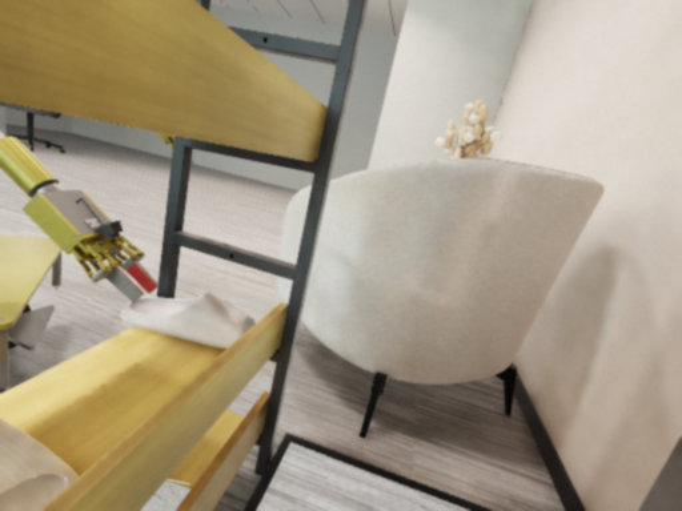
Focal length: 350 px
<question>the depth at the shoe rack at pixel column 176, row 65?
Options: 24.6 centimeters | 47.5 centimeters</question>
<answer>24.6 centimeters</answer>
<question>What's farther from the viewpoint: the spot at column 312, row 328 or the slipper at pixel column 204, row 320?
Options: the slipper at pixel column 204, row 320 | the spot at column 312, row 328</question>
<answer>the spot at column 312, row 328</answer>
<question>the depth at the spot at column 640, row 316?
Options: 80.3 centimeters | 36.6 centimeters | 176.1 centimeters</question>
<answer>80.3 centimeters</answer>
